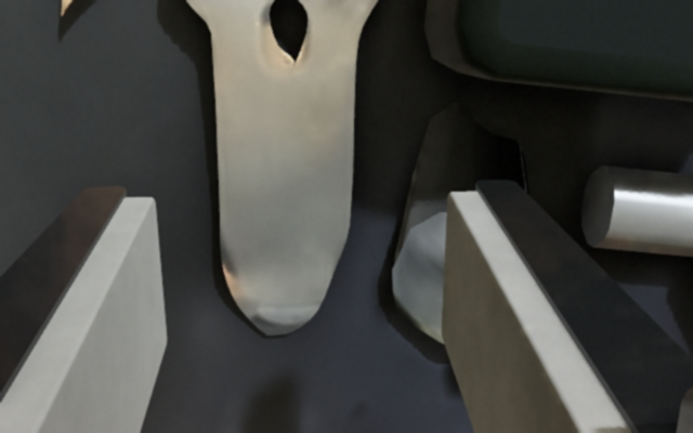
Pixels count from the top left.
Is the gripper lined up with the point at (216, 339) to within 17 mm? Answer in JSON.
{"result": false}
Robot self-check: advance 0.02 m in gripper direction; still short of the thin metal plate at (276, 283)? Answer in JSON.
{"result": true}
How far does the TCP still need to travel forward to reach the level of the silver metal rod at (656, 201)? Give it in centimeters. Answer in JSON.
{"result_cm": 3.9}
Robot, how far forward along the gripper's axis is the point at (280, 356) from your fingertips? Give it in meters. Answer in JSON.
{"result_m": 0.047}
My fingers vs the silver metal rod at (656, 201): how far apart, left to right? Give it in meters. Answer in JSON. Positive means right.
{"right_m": 0.056}
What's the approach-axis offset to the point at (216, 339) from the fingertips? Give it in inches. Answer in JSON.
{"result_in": 1.9}
